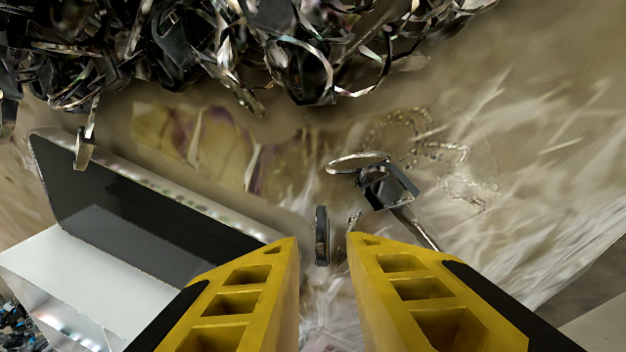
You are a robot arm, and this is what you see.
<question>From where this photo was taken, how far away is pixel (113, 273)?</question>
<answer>around 171 mm</answer>
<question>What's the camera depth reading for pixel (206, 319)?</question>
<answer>around 48 mm</answer>
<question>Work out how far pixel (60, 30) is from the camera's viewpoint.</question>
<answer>around 89 mm</answer>
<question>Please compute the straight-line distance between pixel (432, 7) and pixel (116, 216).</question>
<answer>around 190 mm</answer>
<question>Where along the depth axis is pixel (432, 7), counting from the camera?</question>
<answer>around 68 mm</answer>
